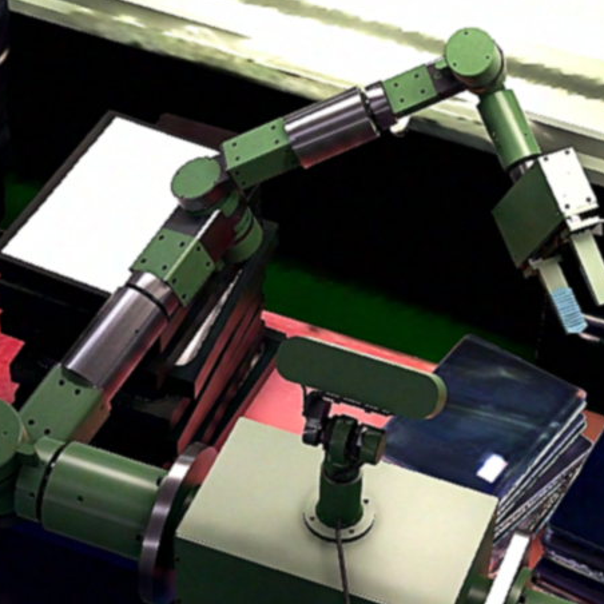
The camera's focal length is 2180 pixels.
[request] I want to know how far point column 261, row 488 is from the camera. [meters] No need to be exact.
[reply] 2.1
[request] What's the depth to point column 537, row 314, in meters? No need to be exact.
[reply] 2.9
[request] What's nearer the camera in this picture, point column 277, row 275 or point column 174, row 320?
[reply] point column 174, row 320
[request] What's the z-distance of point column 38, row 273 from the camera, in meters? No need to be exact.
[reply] 2.5
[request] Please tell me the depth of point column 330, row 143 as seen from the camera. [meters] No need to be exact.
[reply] 2.3
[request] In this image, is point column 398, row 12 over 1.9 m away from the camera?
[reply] Yes.
